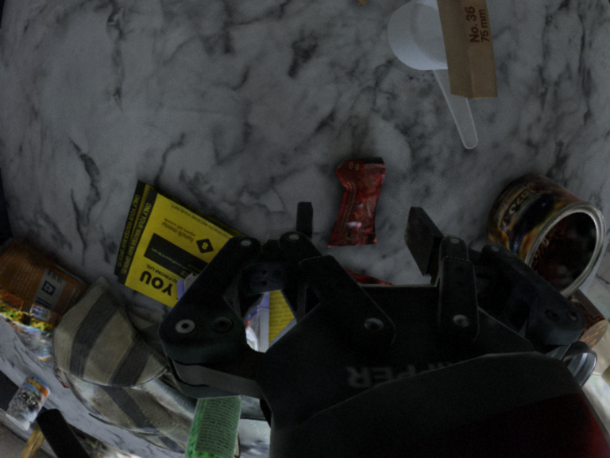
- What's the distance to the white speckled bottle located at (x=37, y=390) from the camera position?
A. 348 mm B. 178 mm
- A
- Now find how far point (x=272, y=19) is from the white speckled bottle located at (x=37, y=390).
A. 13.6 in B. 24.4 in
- B
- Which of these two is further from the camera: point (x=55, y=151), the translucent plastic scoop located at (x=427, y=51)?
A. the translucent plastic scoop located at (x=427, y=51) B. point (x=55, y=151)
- B
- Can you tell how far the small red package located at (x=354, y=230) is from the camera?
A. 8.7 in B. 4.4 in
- A
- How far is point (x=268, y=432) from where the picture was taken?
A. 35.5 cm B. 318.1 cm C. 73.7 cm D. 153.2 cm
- A
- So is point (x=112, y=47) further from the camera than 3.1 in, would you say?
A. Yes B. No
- A
